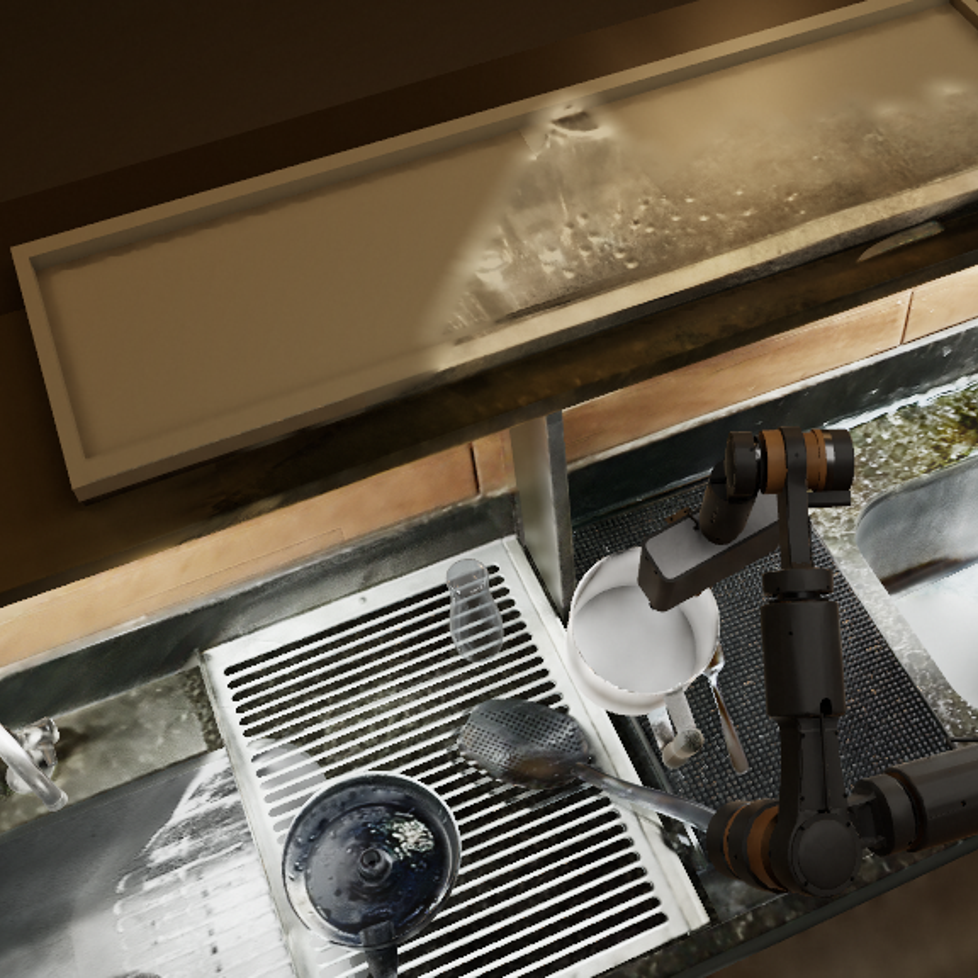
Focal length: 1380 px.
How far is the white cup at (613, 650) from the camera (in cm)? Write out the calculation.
True size ≈ 14.4 cm
Edges: (563, 643), (706, 665)
Size in pixels = sqrt((706 - 563)^2 + (665 - 643)^2) = 145 px
Distance from the camera = focal length * true size / size in pixels = 1380 * 14.4 / 145 = 137.0 cm
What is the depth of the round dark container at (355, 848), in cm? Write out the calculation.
True size ≈ 18.5 cm
Edges: (317, 938), (421, 782)
Size in pixels = sqrt((421 - 317)^2 + (938 - 782)^2) = 187 px
Distance from the camera = focal length * true size / size in pixels = 1380 * 18.5 / 187 = 136.5 cm
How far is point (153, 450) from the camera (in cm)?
117.9
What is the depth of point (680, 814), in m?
1.442
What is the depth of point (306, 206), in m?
1.388
